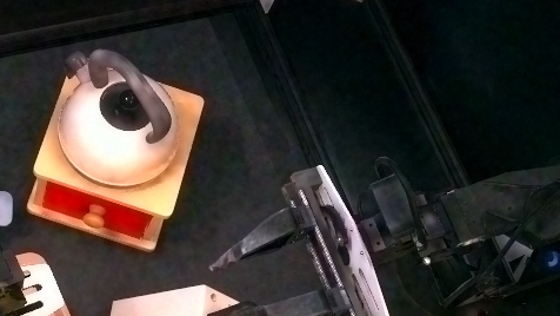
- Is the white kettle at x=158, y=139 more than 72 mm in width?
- yes
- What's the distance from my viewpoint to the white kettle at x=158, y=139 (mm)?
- 985 mm
